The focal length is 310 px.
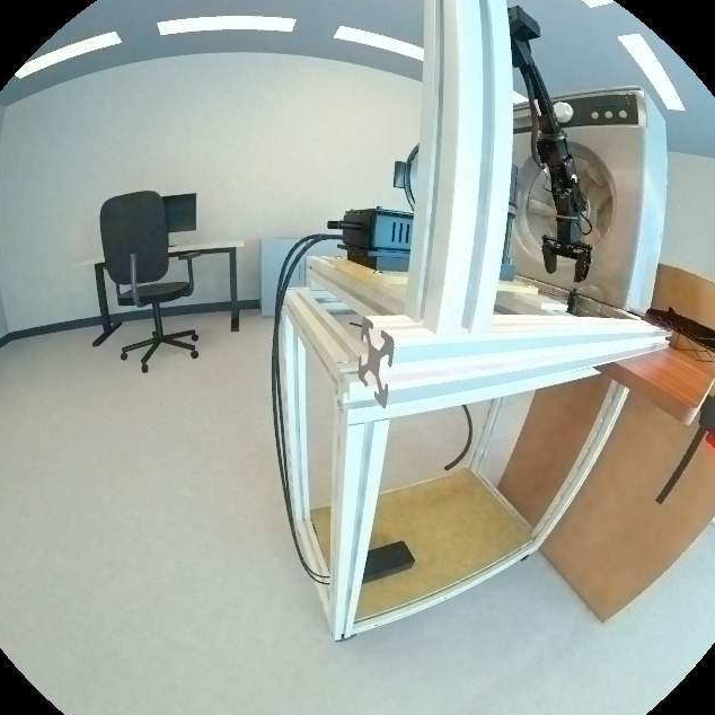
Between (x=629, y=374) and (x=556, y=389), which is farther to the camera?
(x=556, y=389)

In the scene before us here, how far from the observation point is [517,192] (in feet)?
1.933

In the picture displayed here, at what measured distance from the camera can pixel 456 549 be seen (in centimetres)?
66.1

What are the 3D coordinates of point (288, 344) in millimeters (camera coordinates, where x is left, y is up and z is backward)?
(125, 24, -552)

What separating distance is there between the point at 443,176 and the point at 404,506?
847 mm

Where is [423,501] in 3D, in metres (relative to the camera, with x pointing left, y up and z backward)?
(-0.193, -0.416, -0.822)

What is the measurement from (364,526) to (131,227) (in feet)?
6.291

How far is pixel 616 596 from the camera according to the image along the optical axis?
44.4 cm

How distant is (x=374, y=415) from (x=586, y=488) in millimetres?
770

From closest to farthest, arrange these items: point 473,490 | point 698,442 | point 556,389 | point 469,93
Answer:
1. point 469,93
2. point 698,442
3. point 556,389
4. point 473,490

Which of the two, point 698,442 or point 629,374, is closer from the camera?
point 629,374

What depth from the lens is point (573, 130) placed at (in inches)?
15.42

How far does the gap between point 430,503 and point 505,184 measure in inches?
33.99

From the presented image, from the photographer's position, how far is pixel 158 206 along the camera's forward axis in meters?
1.335

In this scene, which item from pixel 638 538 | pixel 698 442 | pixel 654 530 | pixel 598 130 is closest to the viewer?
pixel 698 442

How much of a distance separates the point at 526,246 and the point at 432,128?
0.588 m

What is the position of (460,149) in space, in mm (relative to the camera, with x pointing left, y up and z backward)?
(-48, 97, -116)

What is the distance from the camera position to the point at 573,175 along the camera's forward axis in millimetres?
343

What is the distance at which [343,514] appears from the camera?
0.281 meters

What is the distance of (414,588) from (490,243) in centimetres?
71.9

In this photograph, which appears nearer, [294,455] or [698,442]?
[698,442]

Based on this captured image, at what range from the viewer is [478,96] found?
0.106 metres

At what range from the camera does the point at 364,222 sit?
0.264 meters
